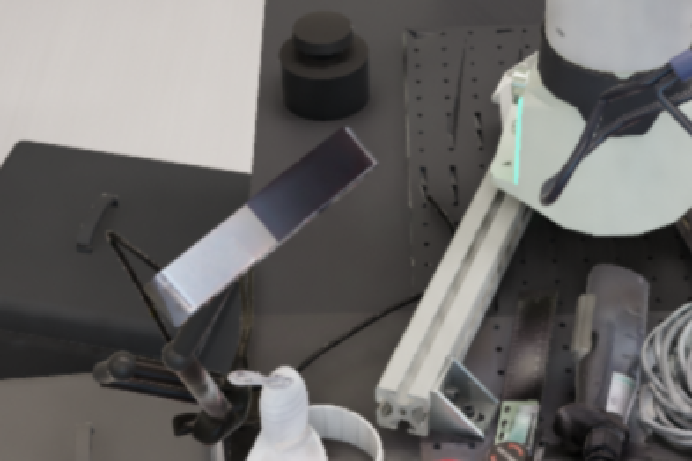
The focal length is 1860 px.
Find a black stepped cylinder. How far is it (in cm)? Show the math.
Position in the image: (328, 41)
Edge pixels: (323, 10), (323, 120)
Size in pixels = 120 - 10 = 110 px
Physical size ~ 9.7 cm
Depth = focal length * physical size / size in pixels = 1860 * 9.7 / 110 = 164.0 cm
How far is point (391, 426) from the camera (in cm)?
136.0
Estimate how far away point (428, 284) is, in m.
1.478
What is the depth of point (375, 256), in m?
1.522
